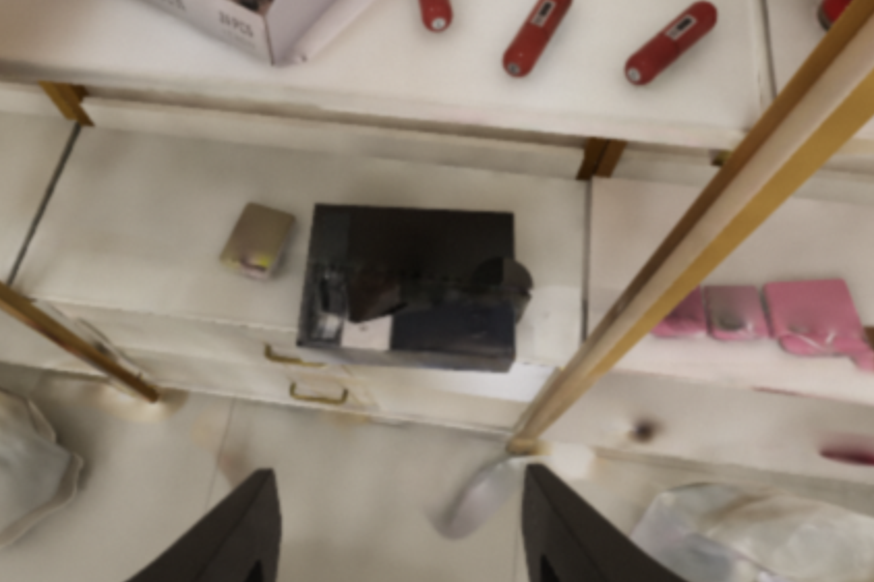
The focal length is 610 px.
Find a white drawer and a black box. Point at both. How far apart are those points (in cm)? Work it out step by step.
White drawer: at (193, 371), depth: about 120.7 cm
Black box: at (440, 276), depth: about 80.6 cm
Gap in the image plane: about 49.2 cm
Depth gap = 120.7 - 80.6 = 40.1 cm
Distance = sqrt(gap in the image plane^2 + depth gap^2) = sqrt(49.2^2 + 40.1^2) = 63.5 cm
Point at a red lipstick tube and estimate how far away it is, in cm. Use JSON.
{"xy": [444, 13], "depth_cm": 40.5}
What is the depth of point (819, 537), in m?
0.98
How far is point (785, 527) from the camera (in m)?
1.02
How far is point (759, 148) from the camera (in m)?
0.36
